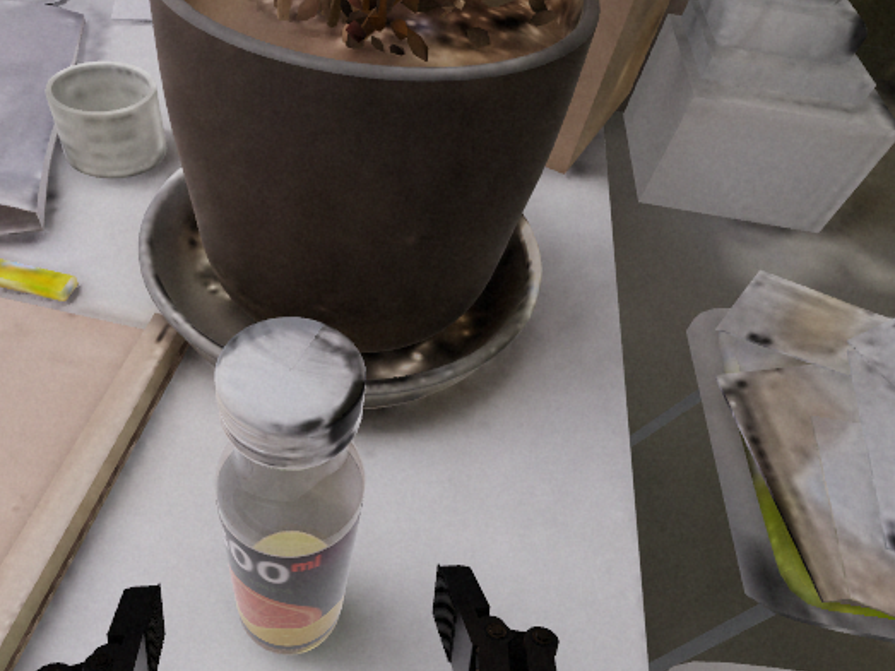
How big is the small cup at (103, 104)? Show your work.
True size ≈ 10.0 cm
Edge pixels: (95, 61), (118, 177)
Apparent size = √((118 - 95)² + (177 - 61)²) = 118 px
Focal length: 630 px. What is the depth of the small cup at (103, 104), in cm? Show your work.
Distance = focal length × true size / apparent size = 630 × 10.0 / 118 = 53.4 cm
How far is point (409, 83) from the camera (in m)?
0.253
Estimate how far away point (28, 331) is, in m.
0.413
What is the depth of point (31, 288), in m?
0.431
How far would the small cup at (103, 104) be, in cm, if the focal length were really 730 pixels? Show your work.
Distance = focal length × true size / apparent size = 730 × 10.0 / 118 = 61.9 cm
